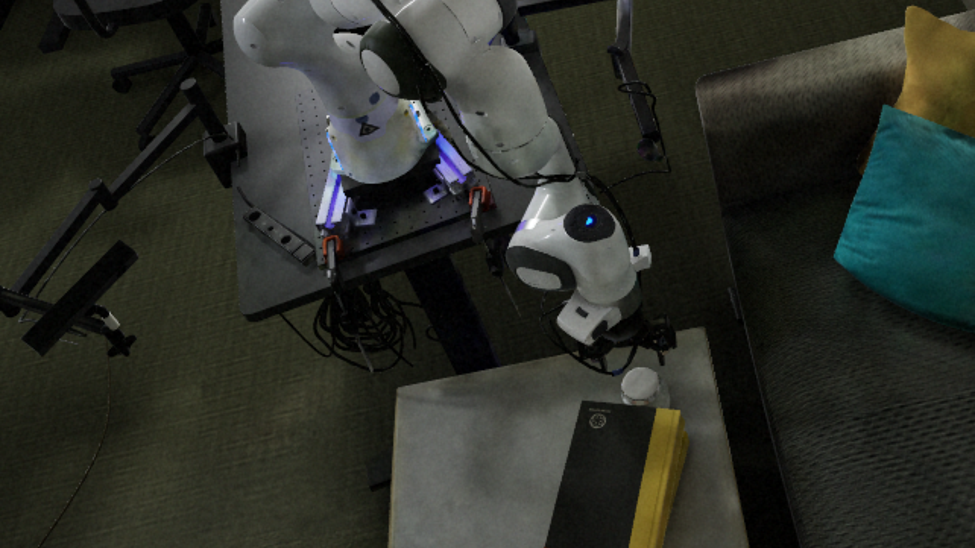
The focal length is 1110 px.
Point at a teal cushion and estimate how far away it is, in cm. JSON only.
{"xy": [943, 251], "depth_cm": 178.1}
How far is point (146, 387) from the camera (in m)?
2.675
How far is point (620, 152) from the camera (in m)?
2.906
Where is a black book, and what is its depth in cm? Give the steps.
Location: (614, 512)
Opposite edges: (563, 470), (672, 490)
Apparent size = √((672 − 563)² + (490 − 470)²) = 111 px
Real size ≈ 16.6 cm
Distance = focal length × real size / apparent size = 1110 × 16.6 / 111 = 166.0 cm
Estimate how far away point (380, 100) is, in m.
1.746
